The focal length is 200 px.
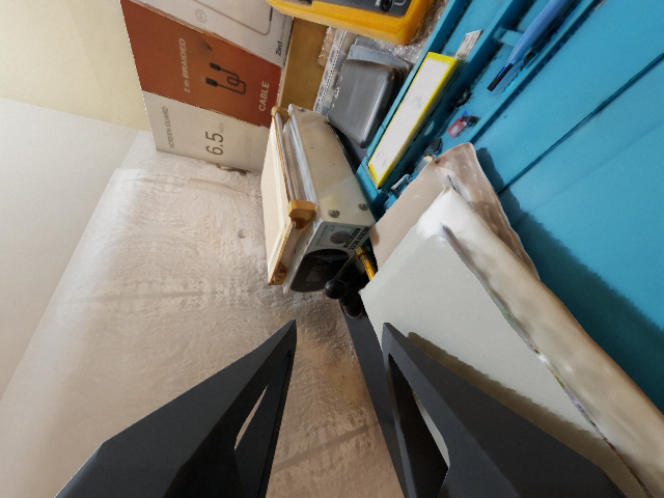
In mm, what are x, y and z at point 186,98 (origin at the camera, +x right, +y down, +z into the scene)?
(-225, -233, 315)

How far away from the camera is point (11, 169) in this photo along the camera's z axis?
0.855 feet

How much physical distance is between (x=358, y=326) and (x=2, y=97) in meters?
0.625

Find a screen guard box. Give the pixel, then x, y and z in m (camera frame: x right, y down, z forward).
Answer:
(187, 122), at (-0.243, -0.212, 0.342)

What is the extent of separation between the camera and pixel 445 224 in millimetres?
96

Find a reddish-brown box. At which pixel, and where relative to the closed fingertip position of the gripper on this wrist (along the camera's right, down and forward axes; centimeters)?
(202, 79), offset (-19.5, -29.5, 19.1)

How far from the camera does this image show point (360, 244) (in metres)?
0.207

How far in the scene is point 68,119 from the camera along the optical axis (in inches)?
13.18

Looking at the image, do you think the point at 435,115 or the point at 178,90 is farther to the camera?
the point at 178,90

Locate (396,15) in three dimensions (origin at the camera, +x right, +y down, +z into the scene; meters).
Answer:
(0.051, -0.184, 0.161)

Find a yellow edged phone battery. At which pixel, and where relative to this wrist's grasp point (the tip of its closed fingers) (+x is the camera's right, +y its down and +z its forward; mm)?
[415,112], offset (59, -146, 43)

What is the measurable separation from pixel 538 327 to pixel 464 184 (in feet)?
0.257

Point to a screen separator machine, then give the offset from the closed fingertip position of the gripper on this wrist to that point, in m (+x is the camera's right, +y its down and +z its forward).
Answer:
[305, 218], offset (-0.027, -0.070, 0.066)

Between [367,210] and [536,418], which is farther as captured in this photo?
[367,210]

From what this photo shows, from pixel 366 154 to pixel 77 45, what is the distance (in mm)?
442

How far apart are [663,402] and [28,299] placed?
1.433 feet

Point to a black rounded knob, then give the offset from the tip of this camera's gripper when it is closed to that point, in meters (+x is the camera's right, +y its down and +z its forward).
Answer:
[350, 289], offset (0.018, 0.005, 0.132)

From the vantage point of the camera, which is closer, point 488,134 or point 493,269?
point 493,269

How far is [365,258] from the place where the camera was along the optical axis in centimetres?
20.3

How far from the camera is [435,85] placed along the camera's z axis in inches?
5.44

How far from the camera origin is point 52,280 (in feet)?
0.711

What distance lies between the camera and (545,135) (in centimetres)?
10.1

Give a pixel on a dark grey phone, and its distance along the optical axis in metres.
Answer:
[355, 99], 0.223 metres
